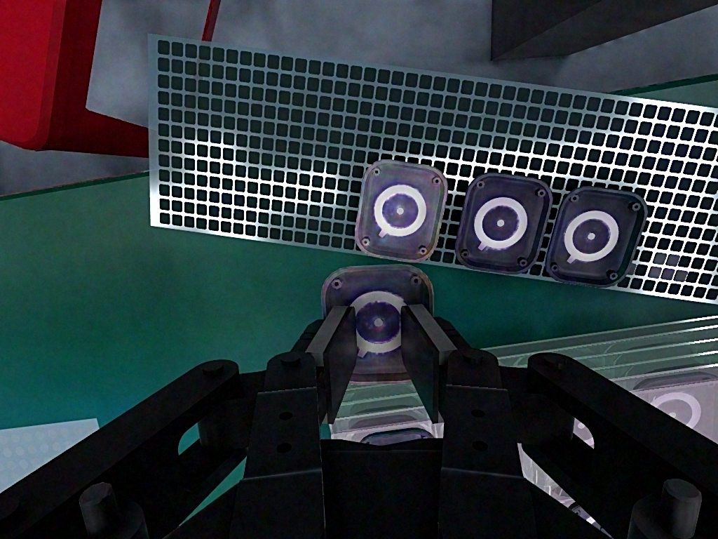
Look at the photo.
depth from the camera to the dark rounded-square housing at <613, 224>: 0.200 m
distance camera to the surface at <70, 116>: 0.512 m
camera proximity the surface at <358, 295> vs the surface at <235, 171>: The surface at <358, 295>
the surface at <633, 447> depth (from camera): 0.082 m
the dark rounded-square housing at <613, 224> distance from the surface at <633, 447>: 0.143 m
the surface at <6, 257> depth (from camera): 0.228 m
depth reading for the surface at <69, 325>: 0.239 m
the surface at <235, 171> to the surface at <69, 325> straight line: 0.126 m
